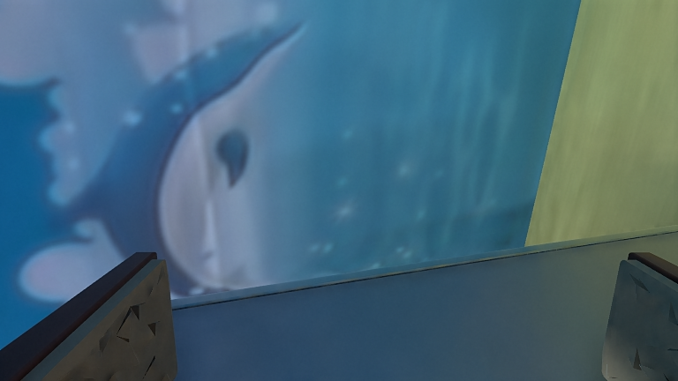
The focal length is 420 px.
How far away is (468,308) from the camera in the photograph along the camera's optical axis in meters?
0.118

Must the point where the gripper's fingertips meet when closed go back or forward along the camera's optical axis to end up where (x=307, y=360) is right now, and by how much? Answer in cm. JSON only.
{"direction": "forward", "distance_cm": 2.3}

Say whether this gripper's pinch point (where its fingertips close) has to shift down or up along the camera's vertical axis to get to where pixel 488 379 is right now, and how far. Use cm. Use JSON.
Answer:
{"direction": "down", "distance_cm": 1.9}

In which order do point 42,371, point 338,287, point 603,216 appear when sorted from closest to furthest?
point 42,371 → point 338,287 → point 603,216

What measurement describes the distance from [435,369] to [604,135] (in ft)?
0.756

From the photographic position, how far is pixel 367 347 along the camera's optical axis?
101 mm

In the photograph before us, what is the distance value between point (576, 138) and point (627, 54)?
5.8 centimetres

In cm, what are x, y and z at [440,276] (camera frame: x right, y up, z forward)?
(3.3, -2.8, 13.5)

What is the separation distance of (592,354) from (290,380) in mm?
71

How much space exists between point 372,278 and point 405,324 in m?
0.026

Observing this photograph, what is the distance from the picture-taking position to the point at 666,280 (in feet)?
0.202

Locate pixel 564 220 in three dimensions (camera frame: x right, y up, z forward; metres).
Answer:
(0.158, -0.021, 0.293)

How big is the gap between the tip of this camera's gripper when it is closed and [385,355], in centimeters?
3.0

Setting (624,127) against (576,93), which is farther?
(576,93)

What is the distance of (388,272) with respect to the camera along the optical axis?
0.445 feet

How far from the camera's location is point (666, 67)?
0.724 feet

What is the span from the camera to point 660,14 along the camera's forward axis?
0.727ft

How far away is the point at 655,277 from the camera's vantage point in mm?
63

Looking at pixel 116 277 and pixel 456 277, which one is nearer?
pixel 116 277

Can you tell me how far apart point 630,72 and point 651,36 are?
0.068 feet

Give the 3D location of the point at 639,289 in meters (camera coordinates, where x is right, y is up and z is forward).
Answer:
(0.046, -0.015, 0.064)

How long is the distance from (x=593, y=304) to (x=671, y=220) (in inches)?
5.91

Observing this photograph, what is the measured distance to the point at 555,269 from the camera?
141 mm

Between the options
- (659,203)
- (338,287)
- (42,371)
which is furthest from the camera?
(659,203)

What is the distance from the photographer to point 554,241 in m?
0.303

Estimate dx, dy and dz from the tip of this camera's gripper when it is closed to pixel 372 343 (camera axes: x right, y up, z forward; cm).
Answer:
(-0.1, -1.5, 2.9)
